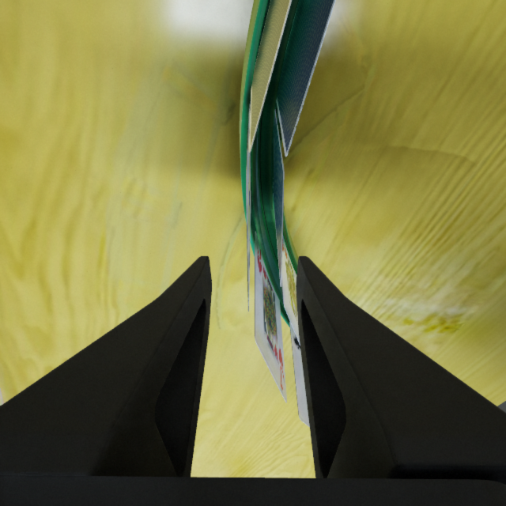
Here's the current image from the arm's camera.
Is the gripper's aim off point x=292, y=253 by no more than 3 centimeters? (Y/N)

N

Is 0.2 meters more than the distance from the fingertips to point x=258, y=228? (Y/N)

Y

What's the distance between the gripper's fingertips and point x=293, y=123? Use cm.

It's 5.4 centimeters.

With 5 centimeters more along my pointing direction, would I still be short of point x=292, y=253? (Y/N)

Y

